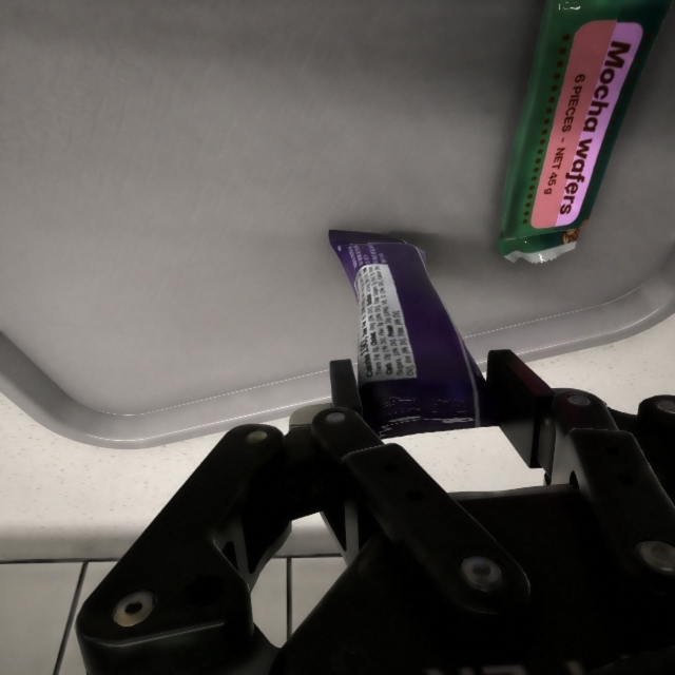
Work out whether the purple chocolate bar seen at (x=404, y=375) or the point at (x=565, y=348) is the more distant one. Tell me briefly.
The point at (x=565, y=348), it's more distant.
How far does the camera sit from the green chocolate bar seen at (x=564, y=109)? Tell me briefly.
It's 20.0 centimetres away.
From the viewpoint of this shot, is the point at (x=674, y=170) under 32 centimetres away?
Yes
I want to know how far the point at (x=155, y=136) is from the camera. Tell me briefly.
About 22.2 centimetres.
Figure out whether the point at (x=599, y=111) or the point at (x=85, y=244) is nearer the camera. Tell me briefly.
The point at (x=599, y=111).
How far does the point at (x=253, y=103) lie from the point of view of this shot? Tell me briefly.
Maybe 21.5 centimetres.
